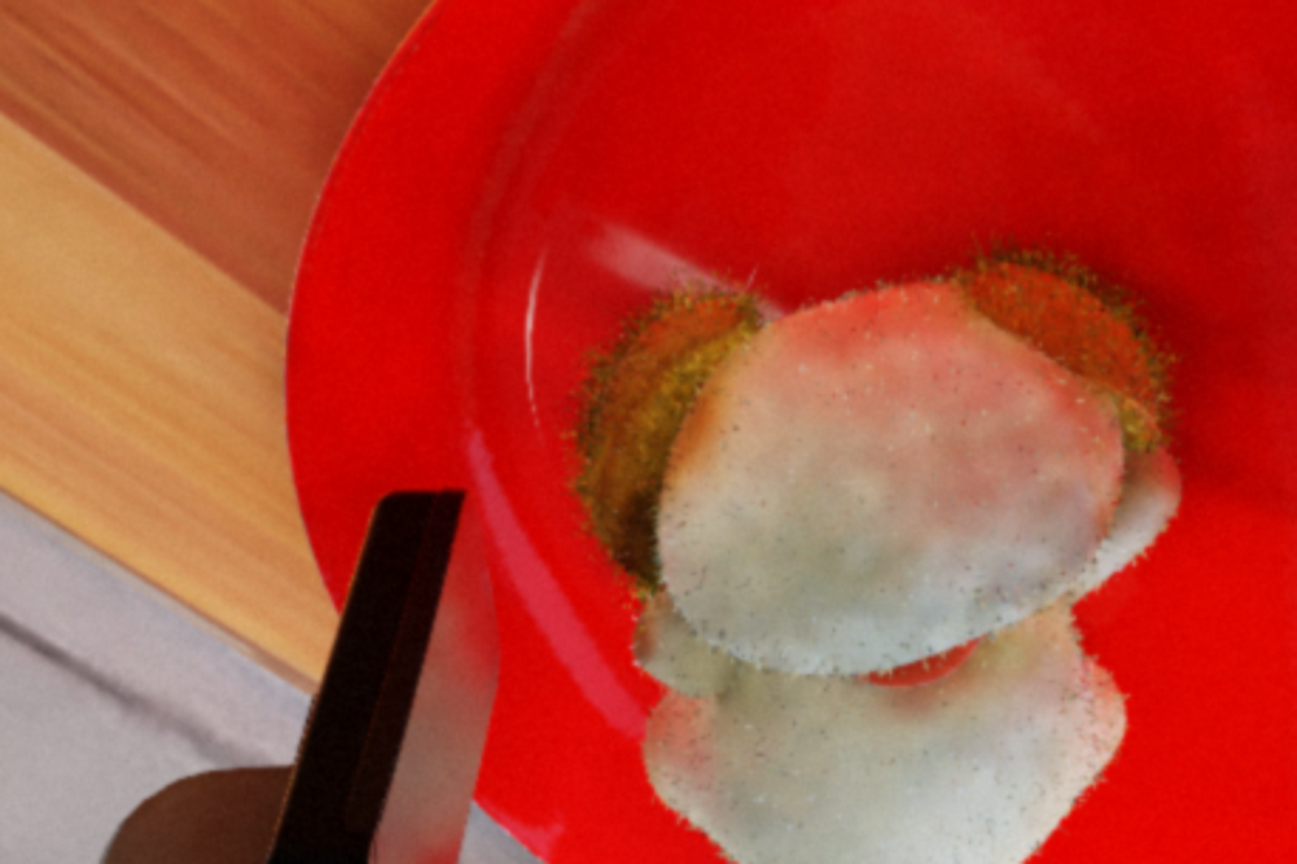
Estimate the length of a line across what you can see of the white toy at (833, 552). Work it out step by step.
True size ≈ 4.8 cm
Opposite edges: (598, 552), (1144, 552)
Size in the image = 1144 − 598 = 546 px
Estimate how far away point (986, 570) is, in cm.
13.3
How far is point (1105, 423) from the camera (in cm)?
14.1
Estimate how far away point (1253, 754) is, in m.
0.20
